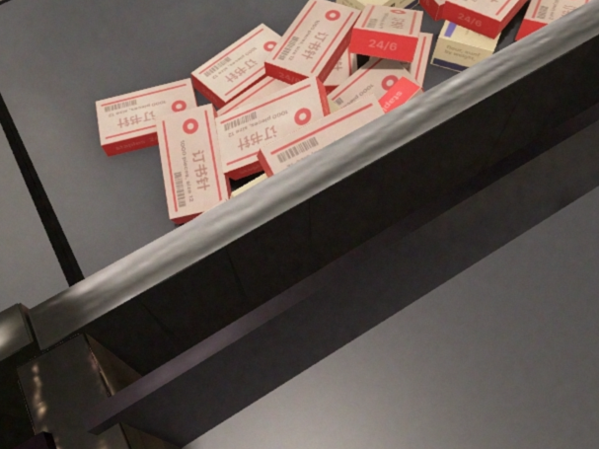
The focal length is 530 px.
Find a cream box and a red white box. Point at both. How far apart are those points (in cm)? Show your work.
Cream box: at (469, 43), depth ≈ 34.5 cm
Red white box: at (181, 146), depth ≈ 32.8 cm
Offset in the image plane ≈ 19.9 cm
Depth offset = 34.5 - 32.8 = 1.7 cm
Distance = √(offset in the image plane² + depth offset²) = √(19.9² + 1.7²) = 20.0 cm
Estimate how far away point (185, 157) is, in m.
0.326
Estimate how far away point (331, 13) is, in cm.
36.3
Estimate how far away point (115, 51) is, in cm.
40.9
